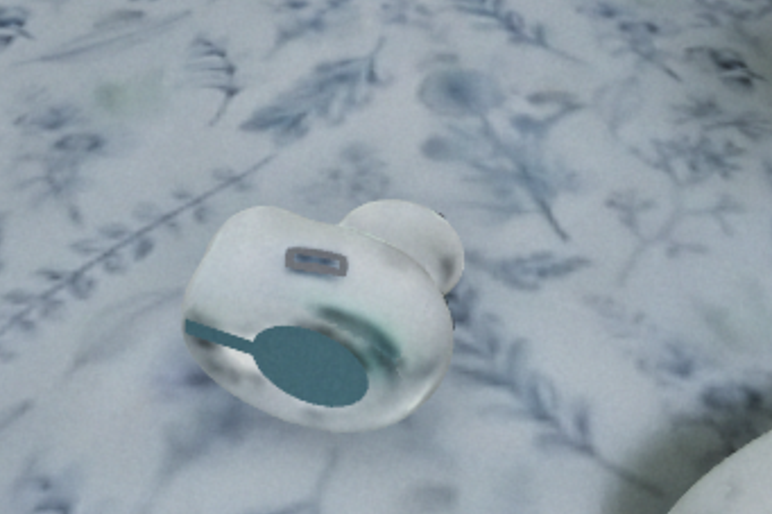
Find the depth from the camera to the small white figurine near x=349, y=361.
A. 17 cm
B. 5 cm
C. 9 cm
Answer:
A.
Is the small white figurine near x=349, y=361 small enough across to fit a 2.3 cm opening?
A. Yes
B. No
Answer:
B.
